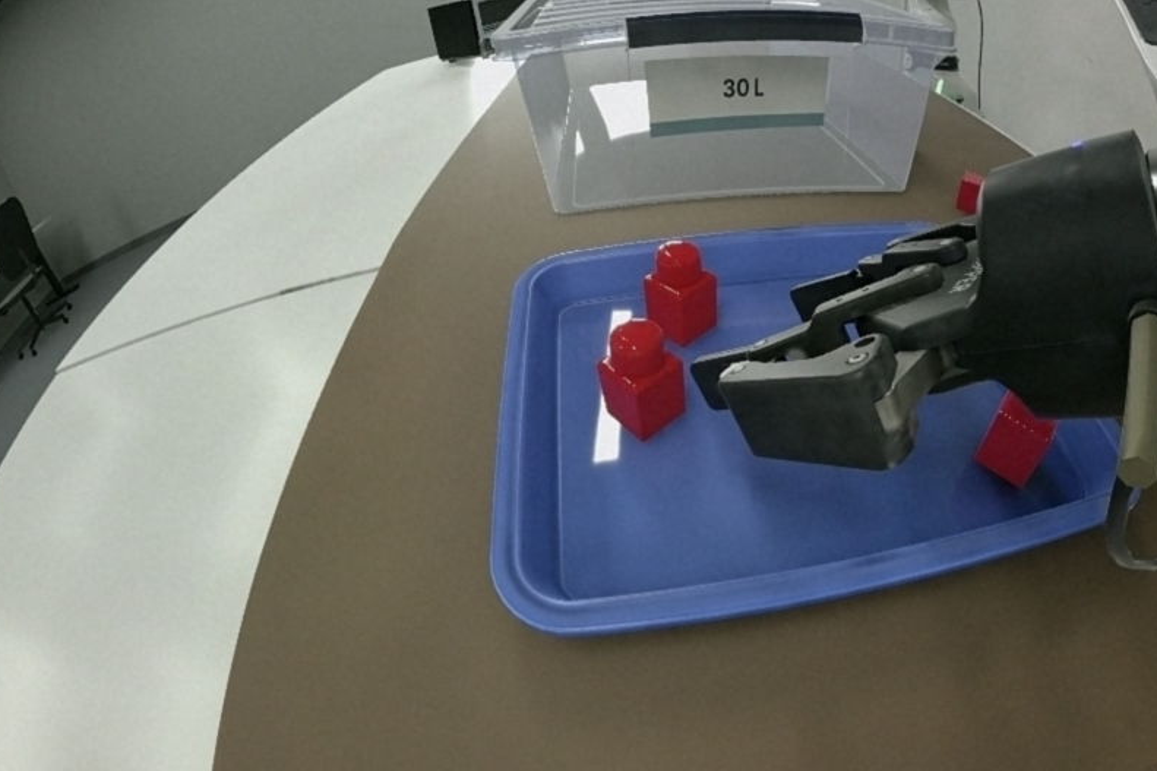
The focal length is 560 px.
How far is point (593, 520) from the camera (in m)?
0.264
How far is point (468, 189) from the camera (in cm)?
54.8
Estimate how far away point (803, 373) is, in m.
0.131
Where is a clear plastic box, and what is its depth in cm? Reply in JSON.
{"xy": [739, 75], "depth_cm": 37.2}
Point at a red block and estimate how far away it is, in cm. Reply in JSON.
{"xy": [675, 309], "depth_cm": 31.6}
